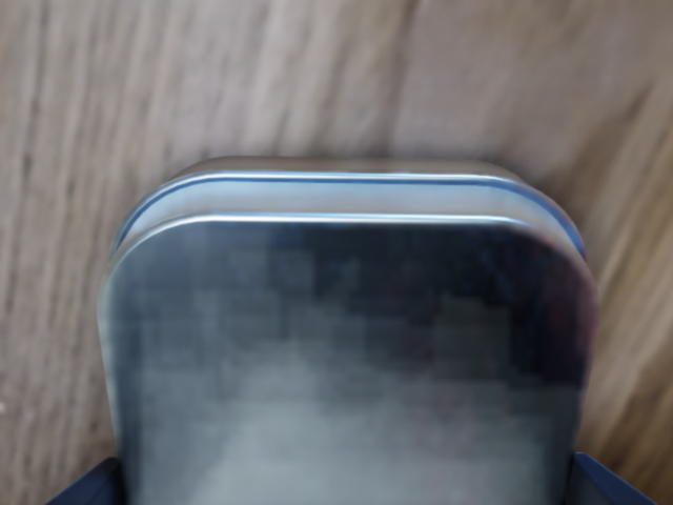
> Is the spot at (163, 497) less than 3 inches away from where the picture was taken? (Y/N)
N
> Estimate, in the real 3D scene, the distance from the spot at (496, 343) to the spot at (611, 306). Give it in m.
My estimate is 0.032 meters.
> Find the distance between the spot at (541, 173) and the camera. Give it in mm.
Its depth is about 104 millimeters.
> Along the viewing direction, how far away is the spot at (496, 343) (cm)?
The spot at (496, 343) sits about 9.0 centimeters away.
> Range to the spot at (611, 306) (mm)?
113 millimeters, roughly.
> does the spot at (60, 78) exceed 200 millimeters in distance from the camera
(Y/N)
N
